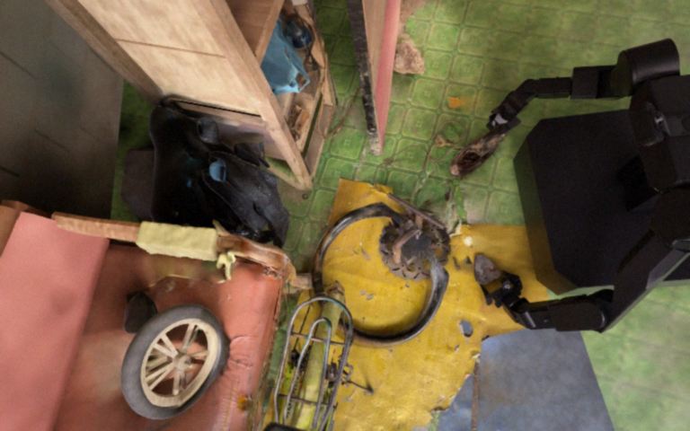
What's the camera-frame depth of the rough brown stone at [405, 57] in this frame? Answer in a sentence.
The camera's distance to the rough brown stone at [405, 57] comes out to 1.94 meters.
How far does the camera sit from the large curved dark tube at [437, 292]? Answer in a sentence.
The camera is separated from the large curved dark tube at [437, 292] by 1.56 meters.
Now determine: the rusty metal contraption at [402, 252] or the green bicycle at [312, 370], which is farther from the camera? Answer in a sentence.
Between the rusty metal contraption at [402, 252] and the green bicycle at [312, 370], the greater distance from the camera belongs to the rusty metal contraption.
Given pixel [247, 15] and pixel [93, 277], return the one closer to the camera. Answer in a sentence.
In the depth comparison of pixel [247, 15] and pixel [93, 277], the closer one is pixel [247, 15].
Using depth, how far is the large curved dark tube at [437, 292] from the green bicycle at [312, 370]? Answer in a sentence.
Between the large curved dark tube at [437, 292] and the green bicycle at [312, 370], the distance is 0.62 meters.
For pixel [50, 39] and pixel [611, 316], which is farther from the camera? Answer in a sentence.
Of pixel [50, 39] and pixel [611, 316], the one farther from the camera is pixel [50, 39].
